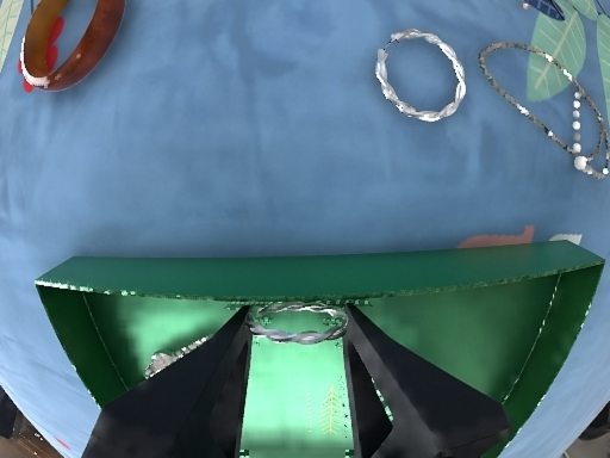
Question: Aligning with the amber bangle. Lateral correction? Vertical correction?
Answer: Left: 8.9 cm, then up: 12.2 cm.

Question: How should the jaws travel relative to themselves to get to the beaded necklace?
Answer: Right: 16.6 cm, then up: 7.1 cm, then forward: 1.5 cm.

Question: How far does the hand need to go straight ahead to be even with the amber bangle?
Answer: About 2.7 cm.

